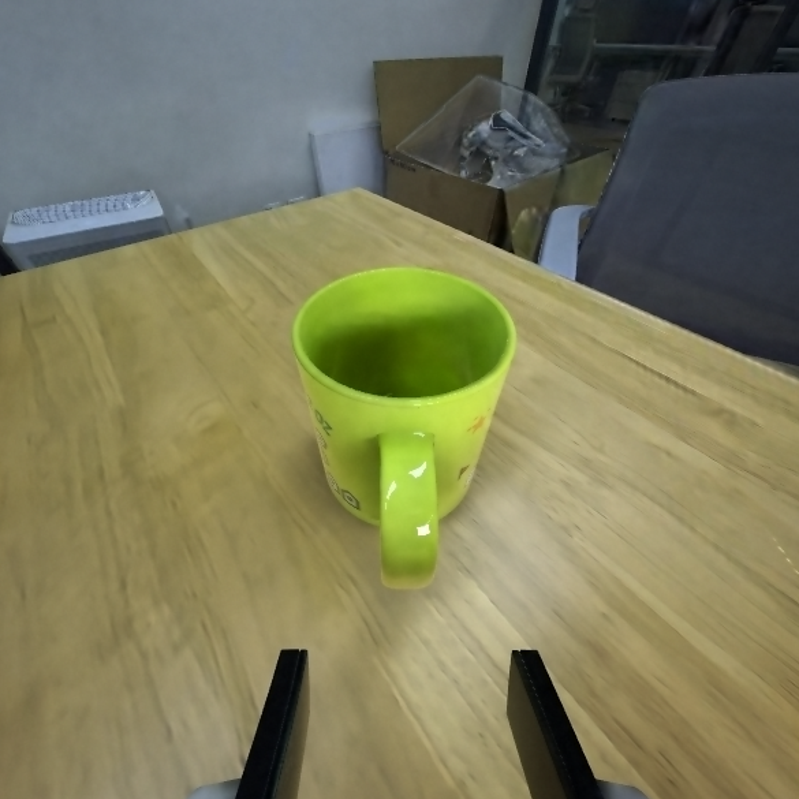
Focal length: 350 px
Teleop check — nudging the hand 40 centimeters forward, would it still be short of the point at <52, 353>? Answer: no
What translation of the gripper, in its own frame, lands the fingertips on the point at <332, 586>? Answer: left: 3.0 centimeters, down: 2.4 centimeters, forward: 5.3 centimeters
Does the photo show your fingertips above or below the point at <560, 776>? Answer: above
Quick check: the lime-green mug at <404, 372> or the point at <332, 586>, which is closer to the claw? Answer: the point at <332, 586>
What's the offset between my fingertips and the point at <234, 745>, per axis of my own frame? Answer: left: 5.9 centimeters, down: 5.0 centimeters, forward: 1.3 centimeters
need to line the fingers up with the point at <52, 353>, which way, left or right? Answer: left
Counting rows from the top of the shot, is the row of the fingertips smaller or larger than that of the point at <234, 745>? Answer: smaller
